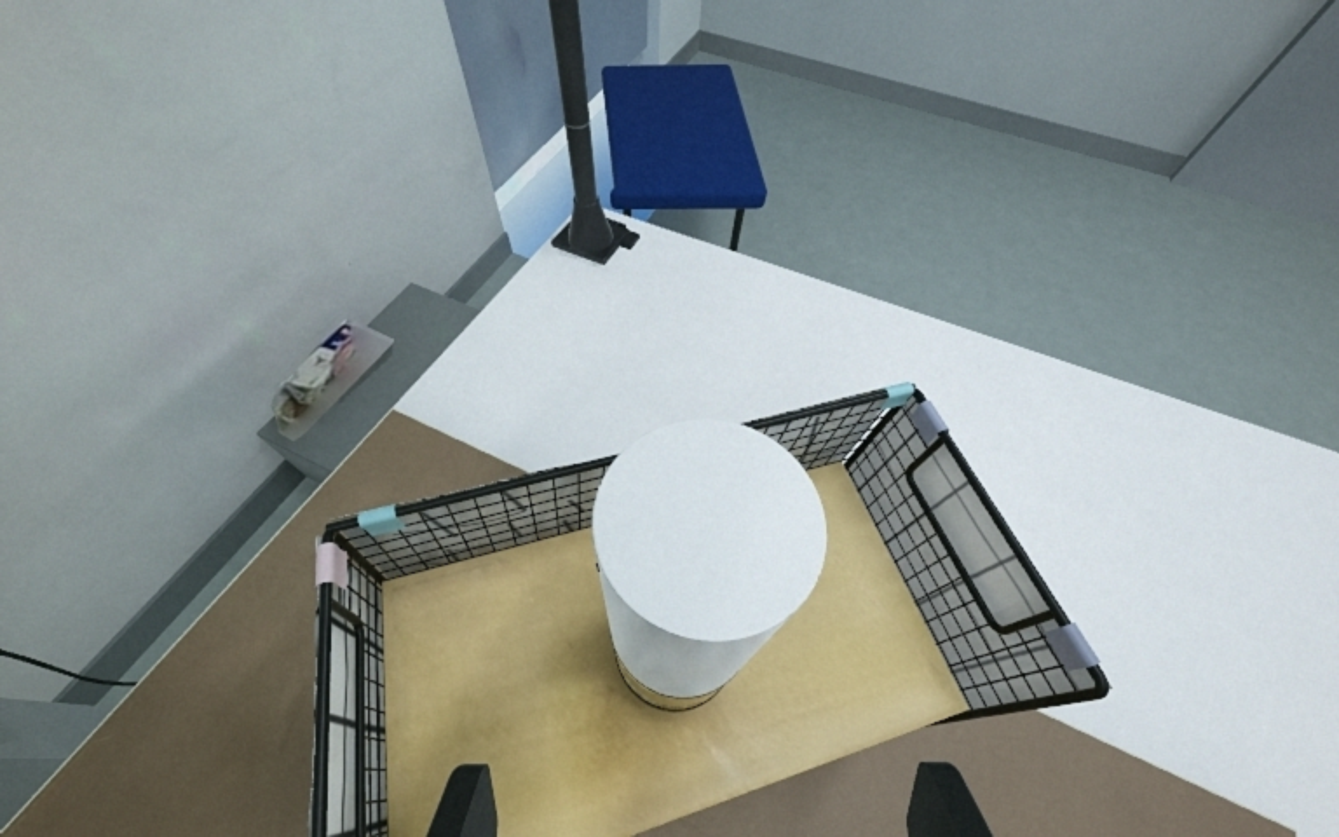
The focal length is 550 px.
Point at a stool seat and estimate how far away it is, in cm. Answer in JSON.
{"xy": [680, 142], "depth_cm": 137.0}
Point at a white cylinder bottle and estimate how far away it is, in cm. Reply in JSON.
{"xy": [738, 527], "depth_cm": 13.1}
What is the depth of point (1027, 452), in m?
0.540
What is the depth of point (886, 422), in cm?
31.7
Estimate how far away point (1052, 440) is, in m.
0.549
